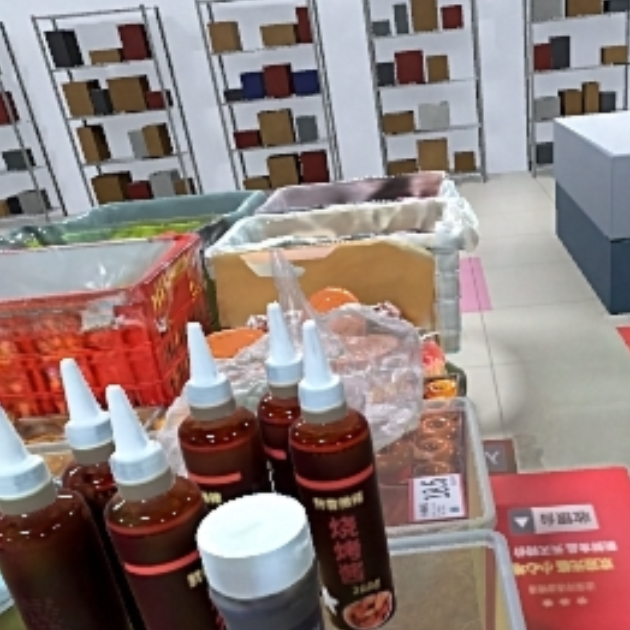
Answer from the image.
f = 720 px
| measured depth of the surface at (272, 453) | 0.48 m |
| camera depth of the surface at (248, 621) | 0.33 m |
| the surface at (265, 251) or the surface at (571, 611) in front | The surface at (265, 251) |
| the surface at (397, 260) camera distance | 1.32 m |
